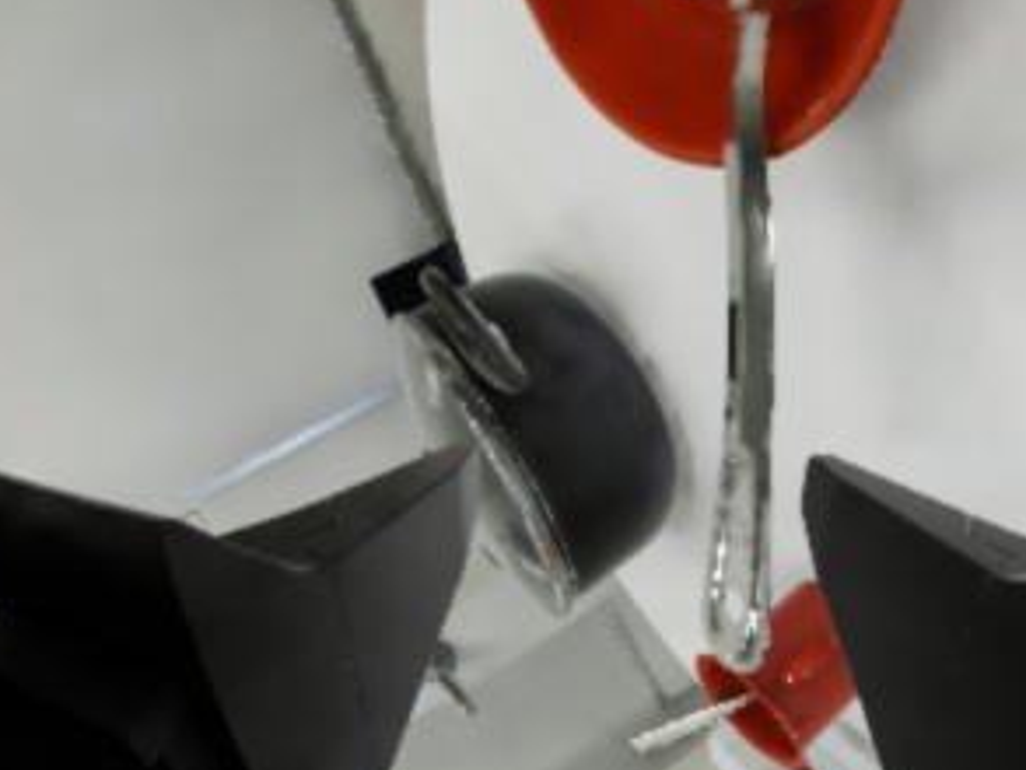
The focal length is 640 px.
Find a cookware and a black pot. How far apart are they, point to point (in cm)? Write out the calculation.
Cookware: pixel (418, 362), depth ≈ 38.7 cm
Black pot: pixel (621, 470), depth ≈ 37.3 cm
Gap across the image ≈ 13.9 cm
Depth gap = 38.7 - 37.3 = 1.4 cm
Distance = √(gap across the image² + depth gap²) = √(13.9² + 1.4²) = 14.0 cm
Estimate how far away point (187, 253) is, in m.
1.075
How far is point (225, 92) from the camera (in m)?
1.105
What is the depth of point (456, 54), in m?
0.428
